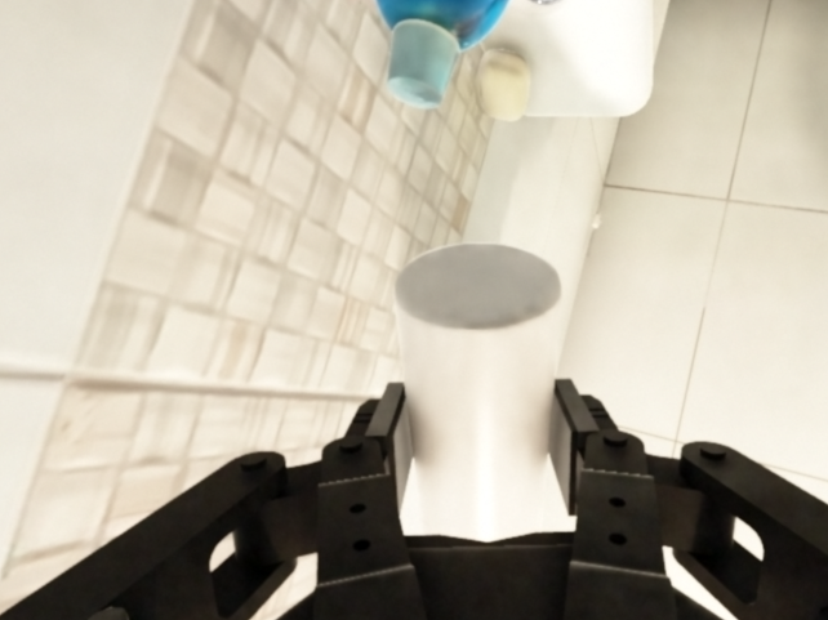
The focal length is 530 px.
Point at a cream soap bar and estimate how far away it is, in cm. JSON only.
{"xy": [503, 99], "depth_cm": 48.4}
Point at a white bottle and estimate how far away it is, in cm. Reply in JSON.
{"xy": [463, 438], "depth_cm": 12.7}
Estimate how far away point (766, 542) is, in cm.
8.7
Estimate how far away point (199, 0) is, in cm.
22.8
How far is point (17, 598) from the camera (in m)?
0.211
